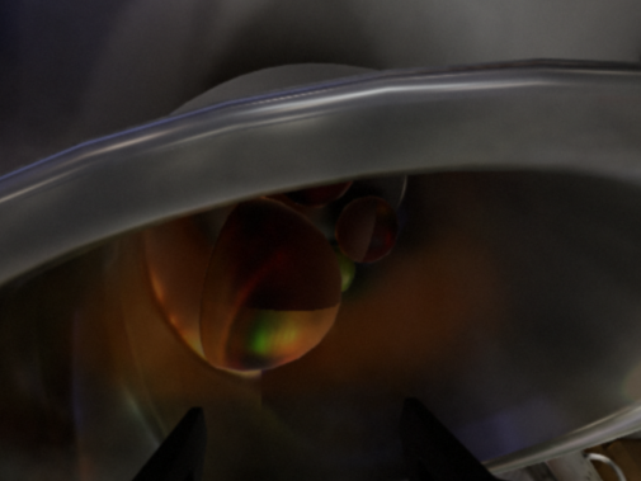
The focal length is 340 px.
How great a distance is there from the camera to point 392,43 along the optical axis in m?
0.120

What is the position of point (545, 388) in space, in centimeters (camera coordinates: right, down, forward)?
(7.5, 5.0, 12.0)

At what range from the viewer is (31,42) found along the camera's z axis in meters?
0.098

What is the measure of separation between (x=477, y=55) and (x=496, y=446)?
0.464ft

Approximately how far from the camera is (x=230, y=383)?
15.3 centimetres

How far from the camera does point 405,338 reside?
0.164 m

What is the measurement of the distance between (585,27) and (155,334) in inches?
7.56

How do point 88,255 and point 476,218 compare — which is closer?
point 88,255

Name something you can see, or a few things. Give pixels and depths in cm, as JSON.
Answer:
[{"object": "small reddish-brown fruit", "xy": [373, 218], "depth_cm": 14.2}]

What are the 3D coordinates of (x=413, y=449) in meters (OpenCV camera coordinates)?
(0.024, 0.056, 0.092)

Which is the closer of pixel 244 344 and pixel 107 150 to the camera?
pixel 107 150

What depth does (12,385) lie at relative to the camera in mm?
71

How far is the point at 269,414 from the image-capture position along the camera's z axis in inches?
6.07

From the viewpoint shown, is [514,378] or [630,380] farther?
[514,378]

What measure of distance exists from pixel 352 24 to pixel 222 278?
0.091 meters

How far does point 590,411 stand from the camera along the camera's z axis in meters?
0.108

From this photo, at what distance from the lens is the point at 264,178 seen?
0.024m

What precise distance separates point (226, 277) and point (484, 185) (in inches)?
3.56
